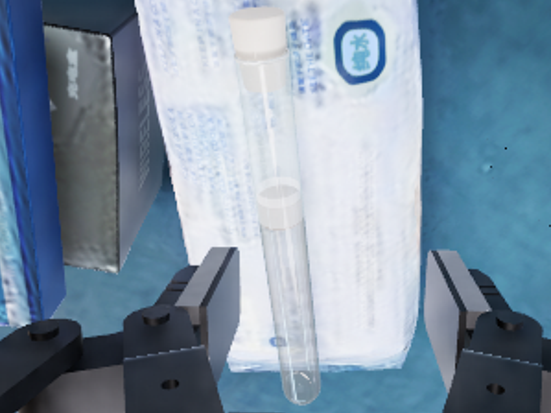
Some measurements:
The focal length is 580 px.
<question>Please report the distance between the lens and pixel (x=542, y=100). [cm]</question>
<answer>~28.4 cm.</answer>
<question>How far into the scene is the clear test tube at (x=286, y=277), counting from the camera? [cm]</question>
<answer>~25.8 cm.</answer>
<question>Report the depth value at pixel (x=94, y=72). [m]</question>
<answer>~0.217 m.</answer>
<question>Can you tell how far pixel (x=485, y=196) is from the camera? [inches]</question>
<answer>~12.5 in.</answer>
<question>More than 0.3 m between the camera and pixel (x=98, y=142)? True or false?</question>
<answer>False.</answer>
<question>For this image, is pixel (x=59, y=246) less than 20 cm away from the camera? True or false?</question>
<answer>False.</answer>
